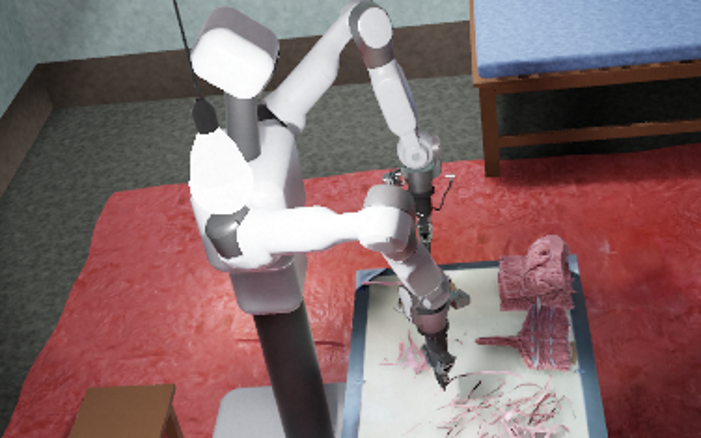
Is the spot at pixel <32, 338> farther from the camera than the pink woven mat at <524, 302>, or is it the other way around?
spot at pixel <32, 338>
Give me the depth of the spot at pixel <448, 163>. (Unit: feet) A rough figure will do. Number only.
14
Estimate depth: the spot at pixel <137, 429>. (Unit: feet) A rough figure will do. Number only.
9
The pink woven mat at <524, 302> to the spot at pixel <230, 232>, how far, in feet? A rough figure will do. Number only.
3
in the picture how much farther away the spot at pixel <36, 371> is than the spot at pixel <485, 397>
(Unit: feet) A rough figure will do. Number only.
4
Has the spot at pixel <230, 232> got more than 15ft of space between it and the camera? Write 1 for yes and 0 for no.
0
